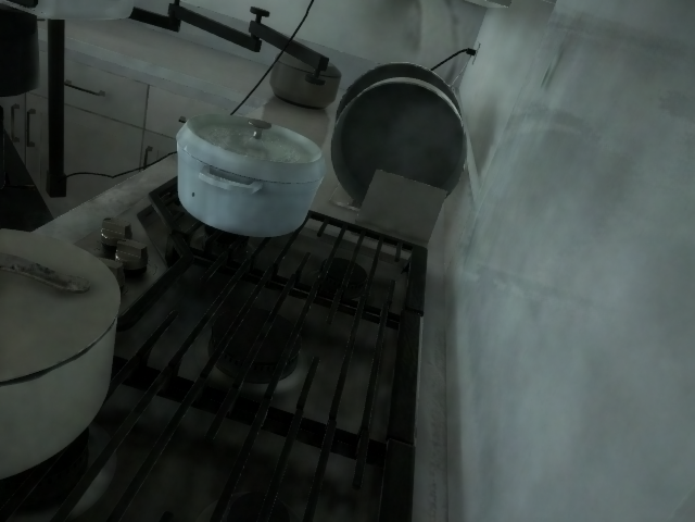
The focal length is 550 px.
Input: Give me the range from the camera to the light blue large pot located at column 225, row 204. Roughly is fine. Answer in a sentence.
Output: It's about 32 inches away.
Input: How far from the camera would you say the white pot located at column 43, row 432 is? Roughly is fine. Tell me briefly.
Output: About 15 inches from the camera.
Input: Taking 40 inches as the threshold, is the stove knob located at column 109, row 237 beyond it from the camera? True or false?
Output: false
Input: nearer the camera? the spot at pixel column 167, row 27 or the hob grate located at column 392, row 483
Reply in plain English.
Output: The hob grate located at column 392, row 483, by the look of it.
Input: which of the spot at pixel column 468, row 433 and the spot at pixel column 356, row 163 does the camera see from farther away
Answer in a sentence.
Output: The farther one is the spot at pixel column 356, row 163.
Input: Report the depth value at the spot at pixel column 415, row 362. Roughly is fine. Tell me briefly.
Output: 27 inches or so.
Input: How far from the camera would you say the spot at pixel column 125, row 147 is? Roughly is fine. Answer in a sentence.
Output: Its depth is about 82 inches.
Input: In this picture, how far from the camera is the spot at pixel column 243, row 385? Roughly is fine. Tell me briefly.
Output: 26 inches from the camera.
